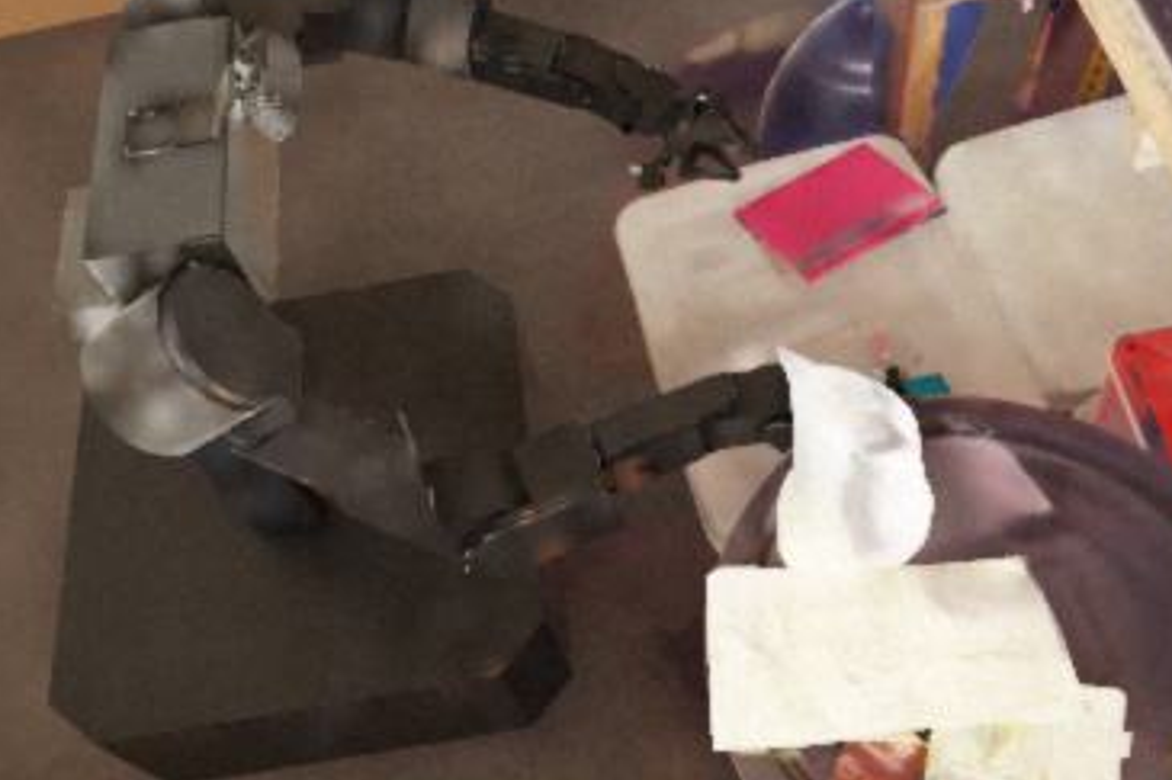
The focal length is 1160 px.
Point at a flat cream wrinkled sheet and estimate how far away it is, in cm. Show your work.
Pixel: (830, 688)
Opposite edges: (709, 659), (1062, 640)
Size in pixels = sqrt((1062 - 709)**2 + (659 - 640)**2) = 354 px
Actual size ~ 29.4 cm
Depth = focal length * actual size / size in pixels = 1160 * 29.4 / 354 = 96.3 cm
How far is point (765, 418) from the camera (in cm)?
117.0
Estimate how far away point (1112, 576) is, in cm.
103.1
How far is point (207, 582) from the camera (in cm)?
143.9
